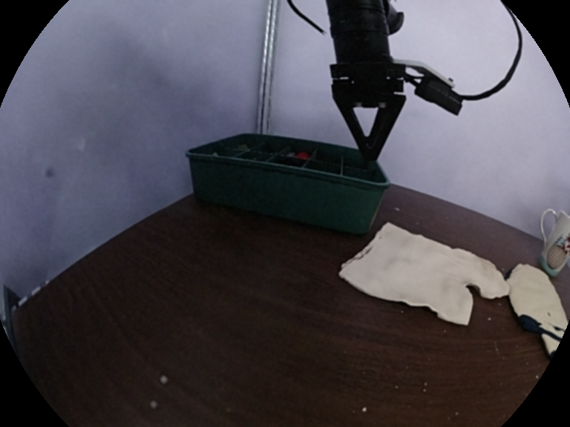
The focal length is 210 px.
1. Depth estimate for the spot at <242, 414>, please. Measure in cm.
8.8 centimeters
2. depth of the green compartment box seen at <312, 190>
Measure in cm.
25.8 centimeters
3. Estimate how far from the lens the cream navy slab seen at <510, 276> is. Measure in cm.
18.5 centimeters
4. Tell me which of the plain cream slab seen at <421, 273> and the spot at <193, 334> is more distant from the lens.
The plain cream slab seen at <421, 273>
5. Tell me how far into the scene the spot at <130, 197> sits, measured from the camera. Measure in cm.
30.4 centimeters
